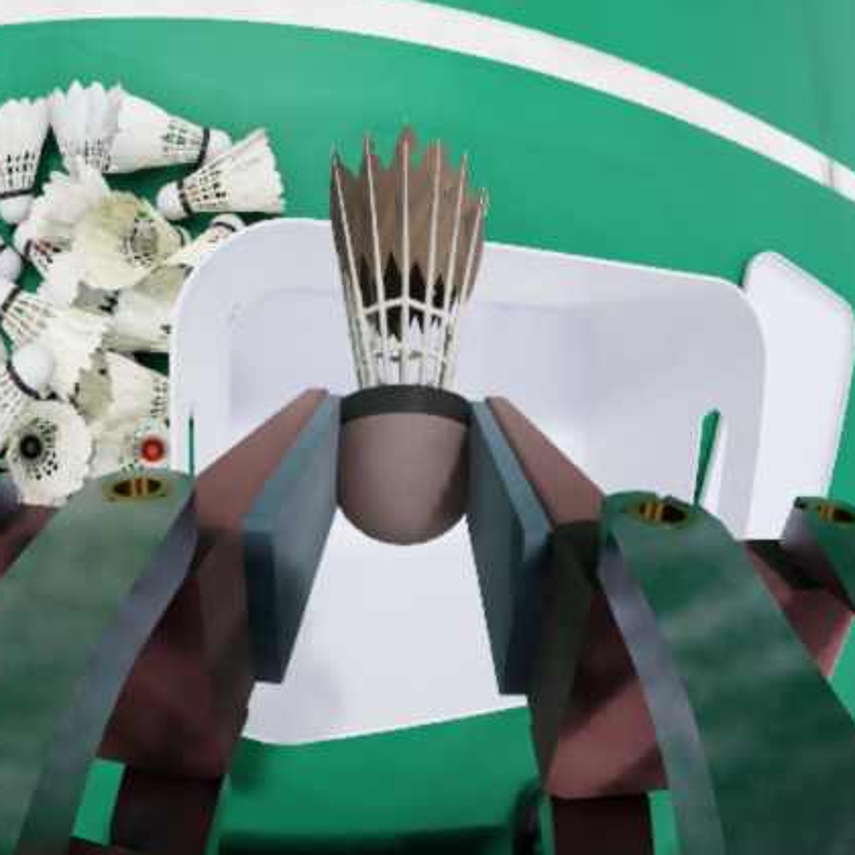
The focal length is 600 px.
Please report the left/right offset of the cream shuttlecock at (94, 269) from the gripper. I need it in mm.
left by 193
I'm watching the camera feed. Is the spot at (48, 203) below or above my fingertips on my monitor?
above
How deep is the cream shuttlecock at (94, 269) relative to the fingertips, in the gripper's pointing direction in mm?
230
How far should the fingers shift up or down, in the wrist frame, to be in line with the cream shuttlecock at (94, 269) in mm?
up by 44
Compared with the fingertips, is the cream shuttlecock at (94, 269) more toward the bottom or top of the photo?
top
